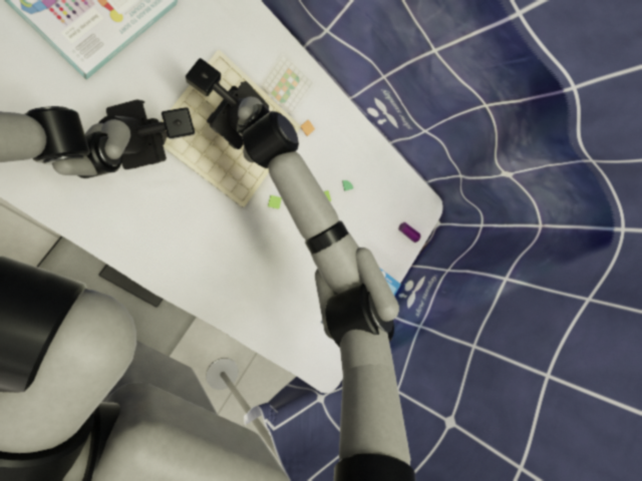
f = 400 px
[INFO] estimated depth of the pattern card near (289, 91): 87 cm.
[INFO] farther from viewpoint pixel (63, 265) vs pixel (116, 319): Pixel (63, 265).
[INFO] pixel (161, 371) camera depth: 60 cm.
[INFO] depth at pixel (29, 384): 27 cm.
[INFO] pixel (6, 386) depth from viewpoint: 27 cm.
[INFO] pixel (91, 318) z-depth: 29 cm.
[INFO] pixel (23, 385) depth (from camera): 27 cm.
